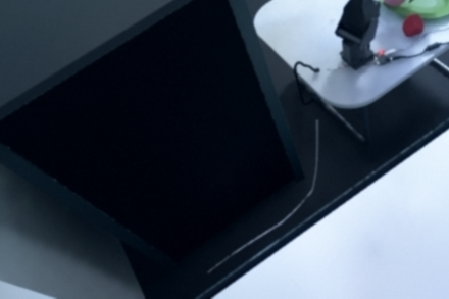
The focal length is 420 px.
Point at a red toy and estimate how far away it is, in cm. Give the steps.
Location: (415, 26)
Edge pixels: (402, 25), (424, 25)
Size in pixels = 424 - 402 = 22 px
Actual size: about 5.5 cm
Depth = focal length * actual size / size in pixels = 420 * 5.5 / 22 = 105.0 cm
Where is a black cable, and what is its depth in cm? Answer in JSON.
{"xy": [435, 46], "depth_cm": 105.5}
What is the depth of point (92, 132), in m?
0.758
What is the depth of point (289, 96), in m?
1.518
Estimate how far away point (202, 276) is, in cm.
124.2
